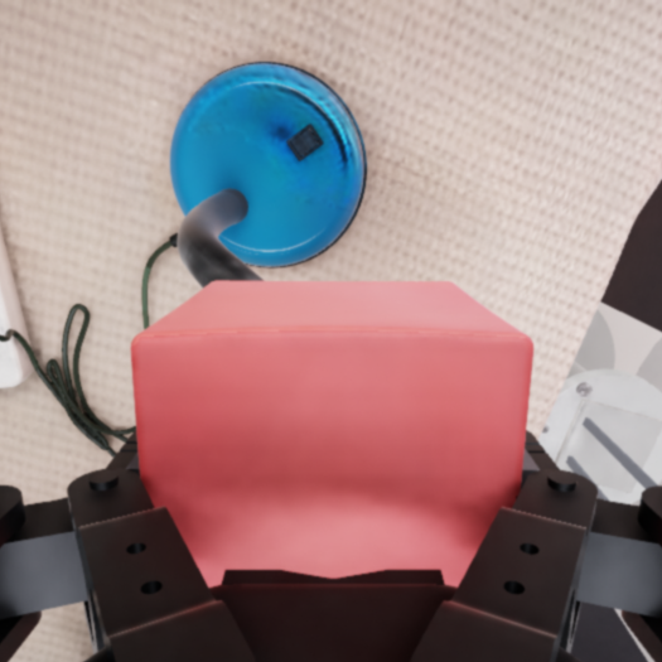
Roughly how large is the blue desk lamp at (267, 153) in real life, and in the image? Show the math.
Physical size ≈ 14.1 cm
Opposite edges: (267, 62), (267, 268)
Size in pixels = 268 - 62 = 206 px
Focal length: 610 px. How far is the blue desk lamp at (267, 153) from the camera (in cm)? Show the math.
Depth = focal length * physical size / size in pixels = 610 * 14.1 / 206 = 41.8 cm
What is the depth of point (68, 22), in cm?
42.8
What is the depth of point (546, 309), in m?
0.496
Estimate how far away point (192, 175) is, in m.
0.433
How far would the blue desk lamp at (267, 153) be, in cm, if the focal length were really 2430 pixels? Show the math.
Depth = focal length * physical size / size in pixels = 2430 * 14.1 / 206 = 166.3 cm
